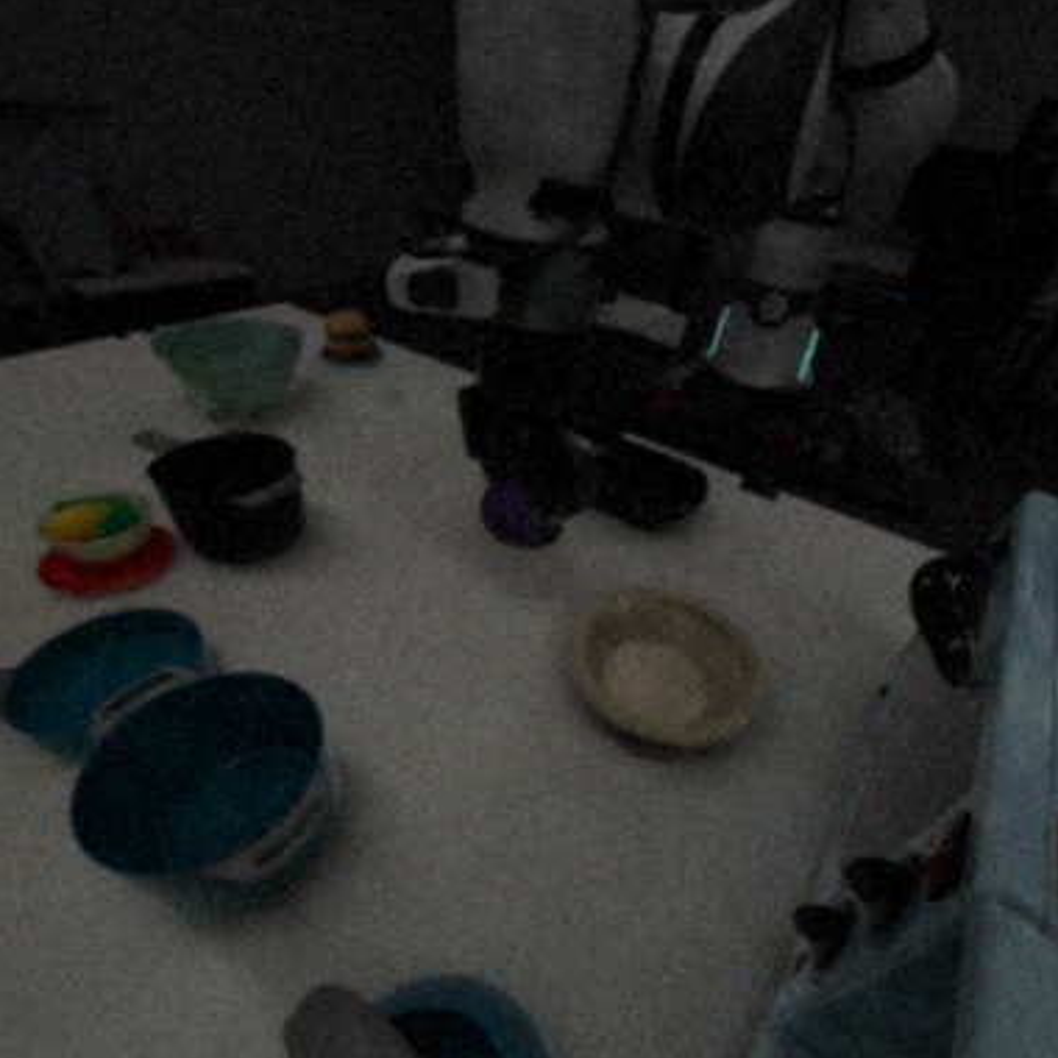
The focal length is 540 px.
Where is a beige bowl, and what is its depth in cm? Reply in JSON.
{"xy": [661, 661], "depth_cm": 47.1}
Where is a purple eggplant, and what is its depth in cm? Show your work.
Position in the image: (505, 510)
Edge pixels: (512, 467), (512, 545)
Size in pixels = 545 - 467 = 78 px
Physical size ≈ 6.2 cm
Depth = focal length × physical size / size in pixels = 540 × 6.2 / 78 = 42.9 cm
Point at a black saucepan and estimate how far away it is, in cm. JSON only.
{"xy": [207, 485], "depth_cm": 53.1}
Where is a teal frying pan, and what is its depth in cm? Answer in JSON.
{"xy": [54, 677], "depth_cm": 39.3}
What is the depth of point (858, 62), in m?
0.583
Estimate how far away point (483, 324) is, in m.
0.340
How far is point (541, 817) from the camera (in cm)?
35.9
